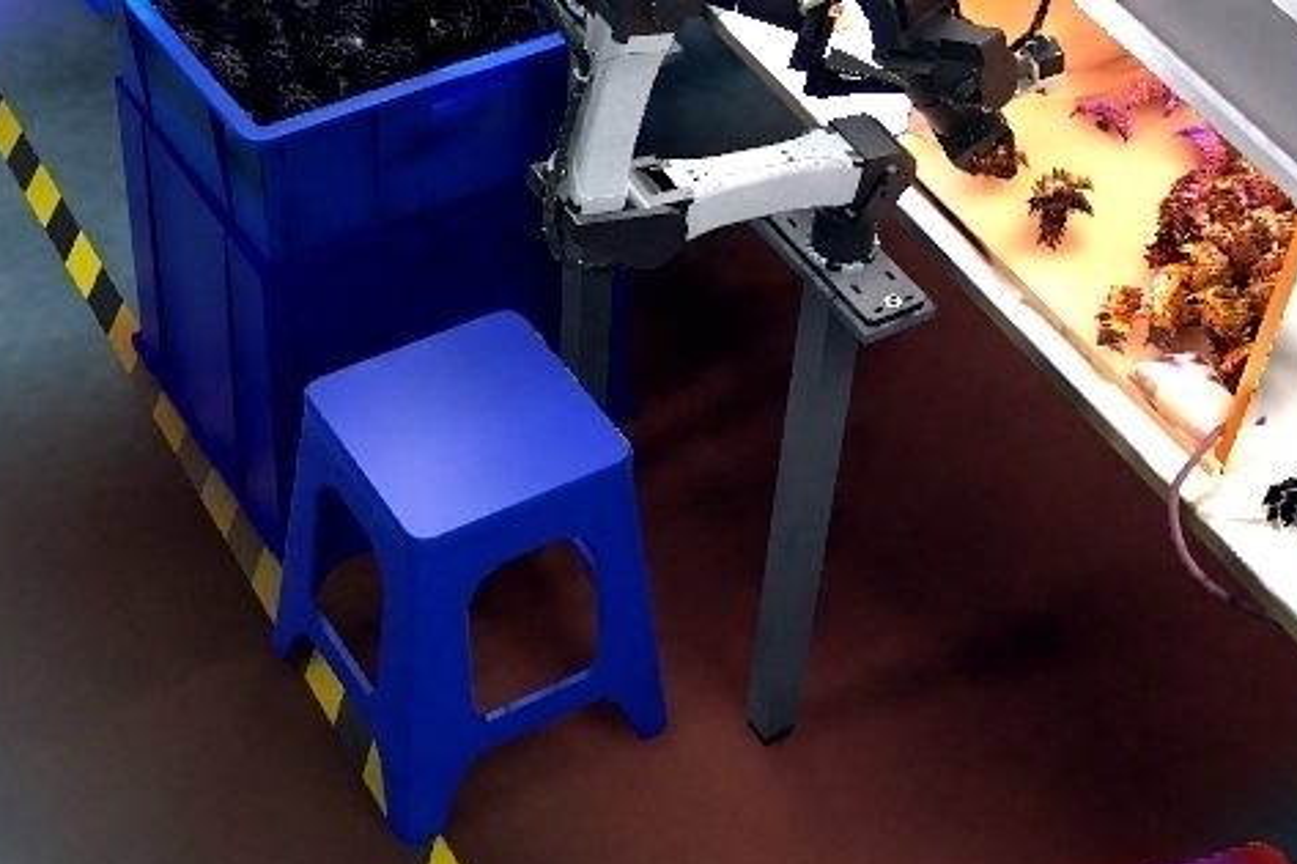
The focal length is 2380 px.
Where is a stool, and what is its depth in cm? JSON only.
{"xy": [470, 448], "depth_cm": 255.6}
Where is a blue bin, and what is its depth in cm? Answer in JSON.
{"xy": [511, 91], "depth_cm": 275.6}
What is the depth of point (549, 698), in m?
2.731
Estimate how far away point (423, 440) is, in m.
2.561
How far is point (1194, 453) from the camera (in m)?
2.143
